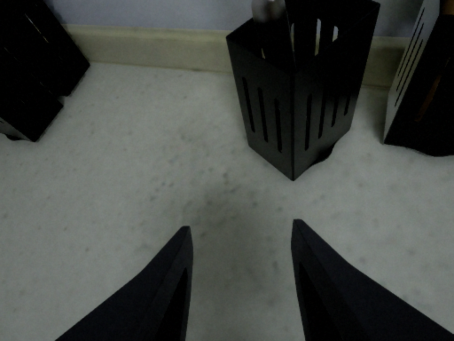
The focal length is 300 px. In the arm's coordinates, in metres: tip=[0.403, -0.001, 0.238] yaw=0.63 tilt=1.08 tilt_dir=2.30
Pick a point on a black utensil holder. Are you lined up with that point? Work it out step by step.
Black utensil holder: at (304, 94)
Going straight down, the gripper lands at: (273, 289)
Offset right in the picture ≈ 0.036 m
Offset up in the picture ≈ 0.101 m
Picture right, in the arm's axes = (cos(yaw), sin(yaw)) = (cos(0.63), sin(0.63)) = (0.808, 0.589)
Picture up, in the arm's axes = (-sin(yaw), cos(yaw)) = (-0.589, 0.808)
Move = offset right × picture right + offset up × picture up = 0.036 × (0.808, 0.589) + 0.101 × (-0.589, 0.808) = (-0.030, 0.103) m
Target = tip + move = (0.403, -0.001) + (-0.030, 0.103) = (0.373, 0.102) m
Length of the move = √((-0.030)² + 0.103²) = 0.107 m
Lined up (within 0.02 m)? 0.107 ≥ 0.02, so no
